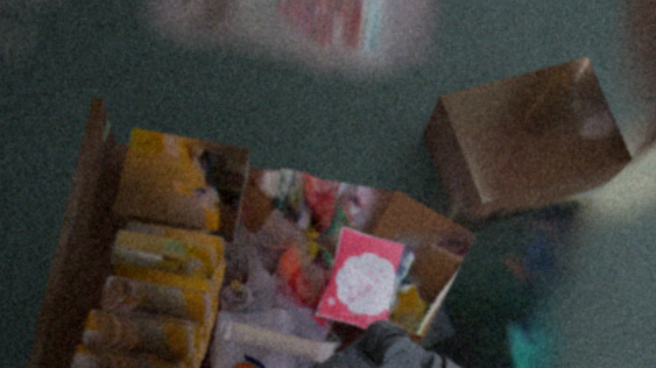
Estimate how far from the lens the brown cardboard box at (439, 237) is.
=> 2.91 m
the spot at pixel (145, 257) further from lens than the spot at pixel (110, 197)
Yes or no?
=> no
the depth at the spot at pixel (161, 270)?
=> 2.66 m
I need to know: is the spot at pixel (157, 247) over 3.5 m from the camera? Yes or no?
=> no
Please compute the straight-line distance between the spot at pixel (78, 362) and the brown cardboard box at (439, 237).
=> 1.01 m
